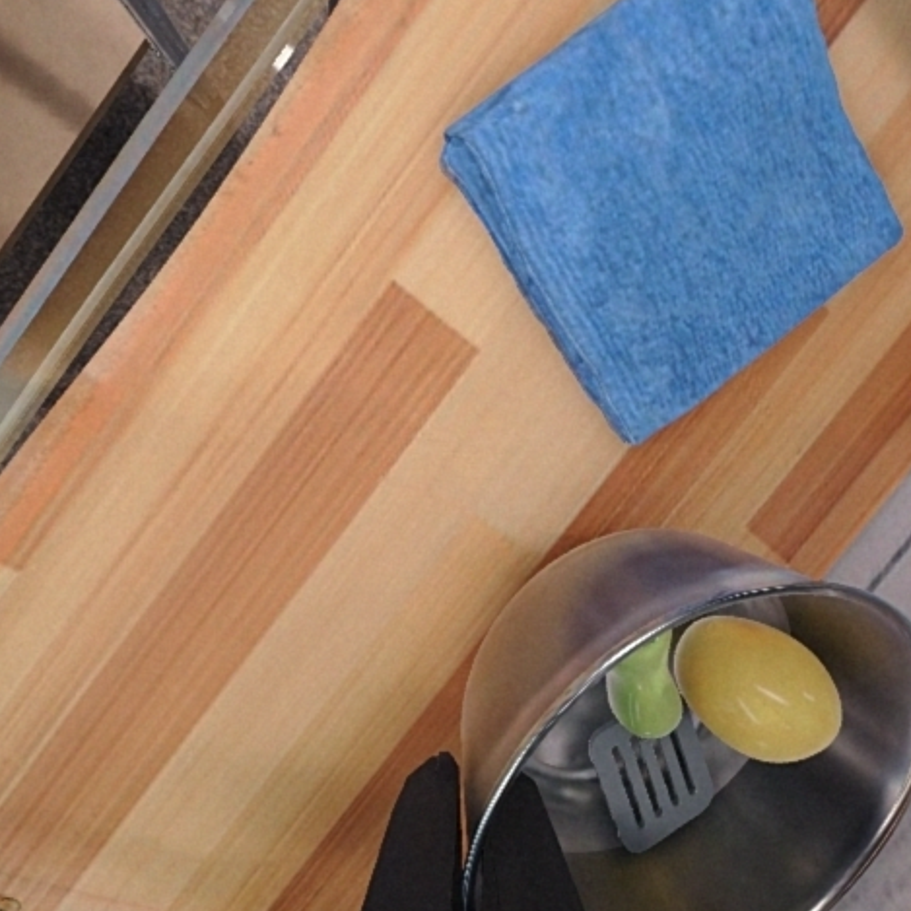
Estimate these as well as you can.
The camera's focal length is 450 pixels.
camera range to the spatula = 10.9 cm
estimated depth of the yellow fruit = 11.0 cm
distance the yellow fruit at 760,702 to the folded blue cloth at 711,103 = 15.3 cm
